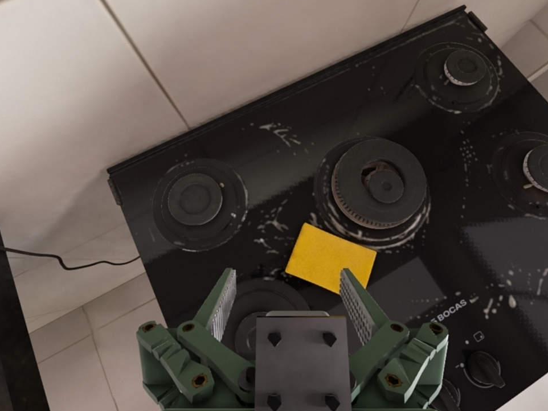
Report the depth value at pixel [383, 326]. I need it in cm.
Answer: 11.9
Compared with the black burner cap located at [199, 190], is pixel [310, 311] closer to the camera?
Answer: yes
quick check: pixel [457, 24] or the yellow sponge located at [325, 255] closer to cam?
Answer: yellow sponge located at [325, 255]
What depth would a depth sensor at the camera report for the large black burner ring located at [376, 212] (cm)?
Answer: 35.4
